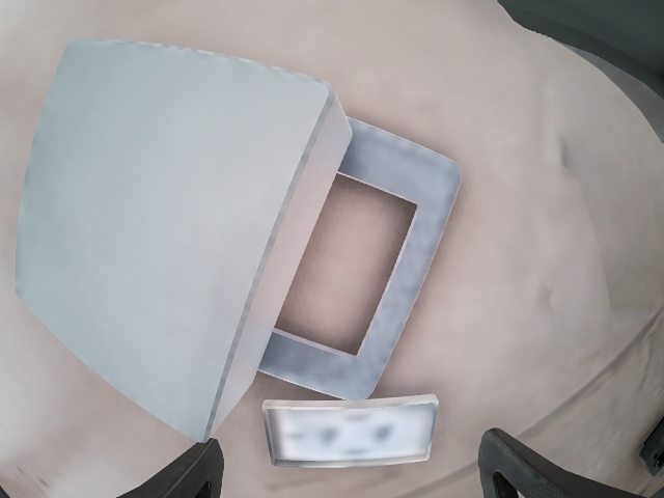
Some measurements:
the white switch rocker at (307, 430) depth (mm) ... 102
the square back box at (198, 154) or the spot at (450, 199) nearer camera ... square back box at (198, 154)
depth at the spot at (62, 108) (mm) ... 54
